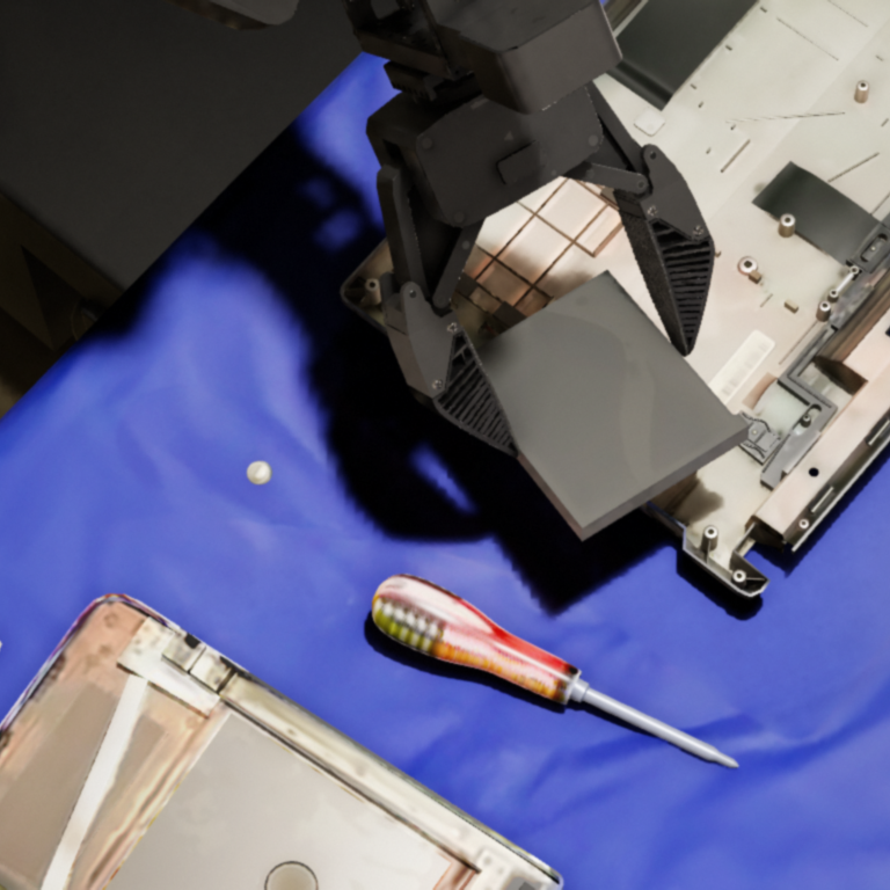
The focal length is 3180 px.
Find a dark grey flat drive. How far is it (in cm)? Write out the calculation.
Pixel: (561, 393)
Edge pixels: (520, 450), (678, 352)
Size in the image = √((678 − 520)² + (450 − 352)²) = 186 px
Physical size ≈ 8.4 cm
Distance = focal length × physical size / size in the image = 3180 × 8.4 / 186 = 143.6 cm
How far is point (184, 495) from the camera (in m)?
1.444
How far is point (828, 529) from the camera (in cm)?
142.4
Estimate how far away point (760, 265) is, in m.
1.473
